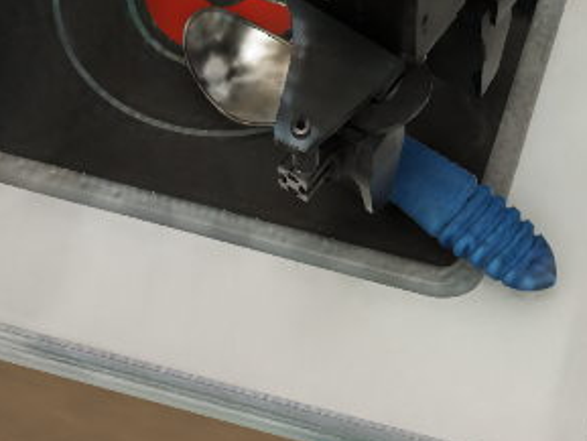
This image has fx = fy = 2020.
[request] Tell me how far it is between point 447,155 and the spoon located at 458,192.
[reply] 1.0 inches.
[request] Tell me how far it is between point 504,29 and point 458,425.
A: 2.8 inches
B: 4.4 inches
C: 6.8 inches
[reply] B: 4.4 inches
[request] Tell me how far it is between point 246,210 and point 66,13.
A: 3.5 inches
B: 1.7 inches
C: 7.2 inches
D: 0.9 inches
[reply] A: 3.5 inches
[request] Tell me how far it is between point 468,342 and point 413,348.
A: 1.3 inches
B: 0.6 inches
[reply] B: 0.6 inches
[request] In this picture, how far from the camera is the spoon located at 458,192?
A: 13.2 inches
B: 22.8 inches
[reply] B: 22.8 inches
[request] From the camera, how far is point 458,425?
A: 5.4 inches
B: 22.3 inches
C: 2.7 inches
D: 11.0 inches
[reply] B: 22.3 inches
[request] What distance separates point 468,342 from the camera?
A: 22.8 inches
B: 52.8 inches
C: 14.9 inches
D: 34.7 inches
[reply] A: 22.8 inches
